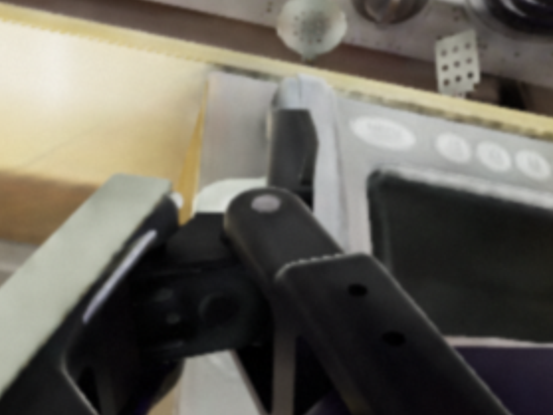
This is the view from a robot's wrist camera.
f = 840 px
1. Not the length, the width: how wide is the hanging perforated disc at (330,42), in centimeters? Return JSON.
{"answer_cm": 4.1}
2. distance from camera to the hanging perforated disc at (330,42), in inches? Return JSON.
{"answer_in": 20.1}
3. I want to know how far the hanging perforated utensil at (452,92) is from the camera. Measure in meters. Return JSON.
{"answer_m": 0.520}
